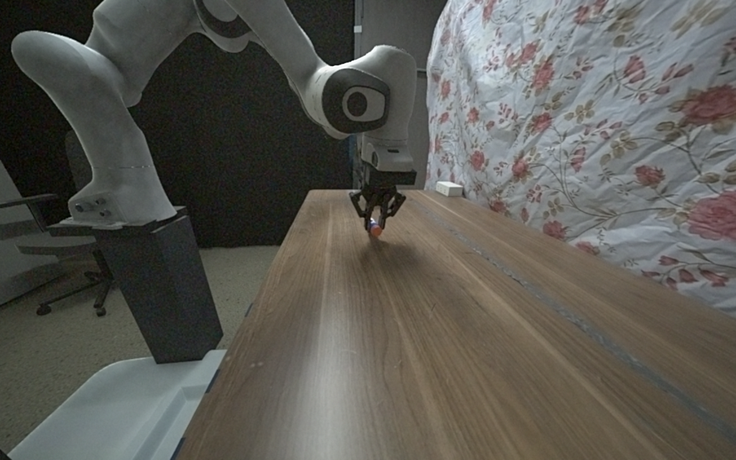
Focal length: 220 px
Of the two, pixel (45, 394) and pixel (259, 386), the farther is pixel (45, 394).
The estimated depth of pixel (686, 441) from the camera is 18.9 cm.
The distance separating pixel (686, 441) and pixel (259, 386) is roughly 38.9 cm.
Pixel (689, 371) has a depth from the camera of 24.9 cm.
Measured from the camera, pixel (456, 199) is 99.9 cm away.
